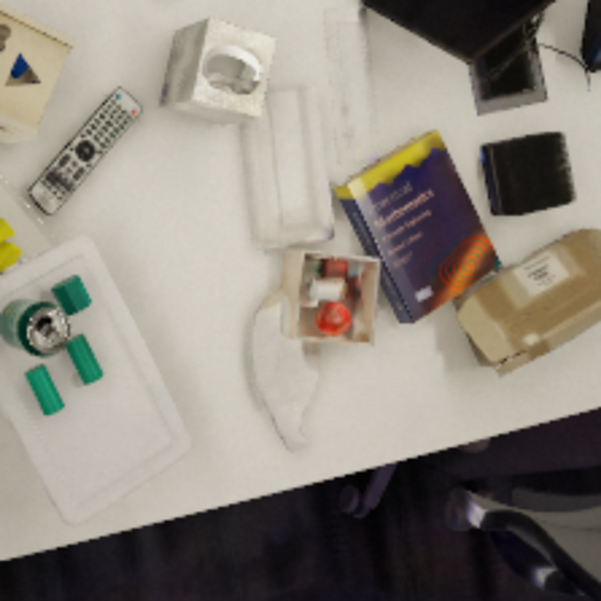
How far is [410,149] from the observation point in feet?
6.59

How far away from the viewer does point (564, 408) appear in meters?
2.21

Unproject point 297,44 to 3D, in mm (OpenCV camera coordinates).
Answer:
(-3, -386, 1968)

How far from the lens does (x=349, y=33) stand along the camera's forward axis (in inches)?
78.94

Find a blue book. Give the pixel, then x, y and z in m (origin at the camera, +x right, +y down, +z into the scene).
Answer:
[443,243], at (0.218, -0.088, 2.042)

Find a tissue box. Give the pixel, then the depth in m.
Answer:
(225,92), 1.776 m

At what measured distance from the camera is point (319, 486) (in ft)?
9.40

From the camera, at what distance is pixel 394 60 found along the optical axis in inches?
80.49

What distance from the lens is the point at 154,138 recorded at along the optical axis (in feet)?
6.14

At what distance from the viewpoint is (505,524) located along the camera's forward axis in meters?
2.22

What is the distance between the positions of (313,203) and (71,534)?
0.59 m

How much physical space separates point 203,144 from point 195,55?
0.17m

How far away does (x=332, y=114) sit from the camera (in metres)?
2.00

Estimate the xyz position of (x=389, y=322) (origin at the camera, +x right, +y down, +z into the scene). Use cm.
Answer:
(13.5, 3.1, 205.8)
